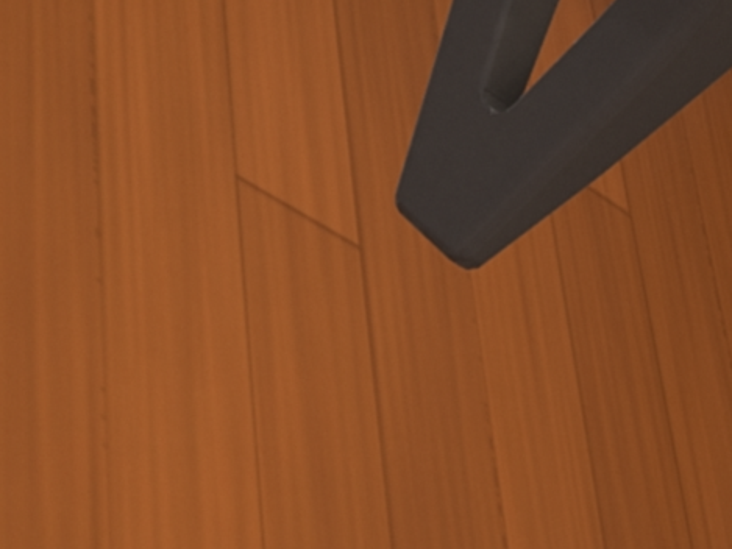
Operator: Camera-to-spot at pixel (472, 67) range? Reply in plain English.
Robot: Roughly 24.2 cm.
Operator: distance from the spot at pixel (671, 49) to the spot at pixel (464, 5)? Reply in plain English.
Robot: Straight line: 3.2 cm.
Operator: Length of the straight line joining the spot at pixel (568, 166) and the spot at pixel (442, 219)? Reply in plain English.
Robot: I'd say 1.6 cm.
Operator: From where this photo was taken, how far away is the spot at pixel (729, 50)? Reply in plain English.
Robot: Maybe 22.3 cm.
